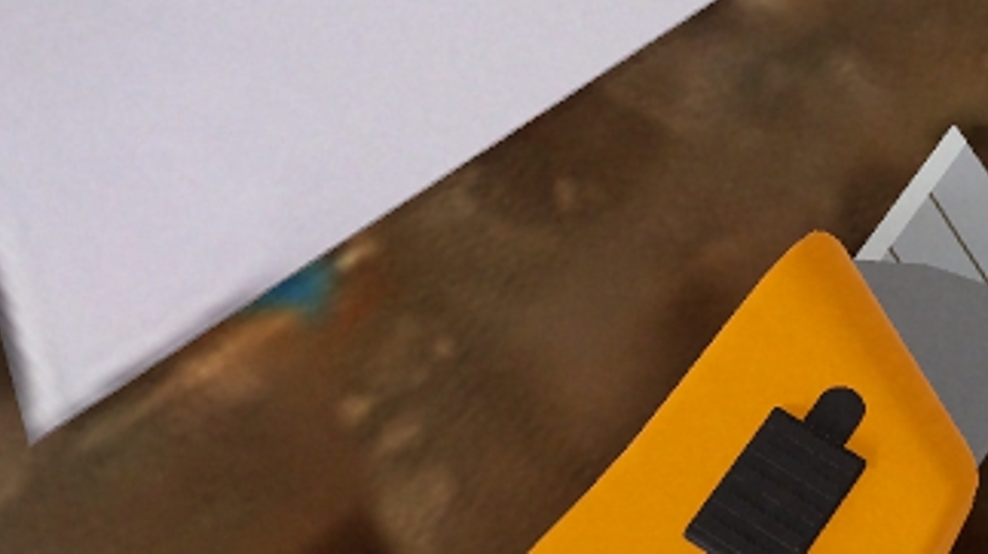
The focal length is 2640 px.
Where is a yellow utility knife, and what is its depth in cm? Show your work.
Location: (802, 414)
Edges: (728, 324), (962, 524)
Apparent size = sqrt((962 - 728)**2 + (524 - 324)**2) = 308 px
Real size ~ 2.5 cm
Distance = focal length * real size / apparent size = 2640 * 2.5 / 308 = 21.4 cm
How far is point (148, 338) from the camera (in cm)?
23.0
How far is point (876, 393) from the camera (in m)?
0.218
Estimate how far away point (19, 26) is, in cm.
24.9
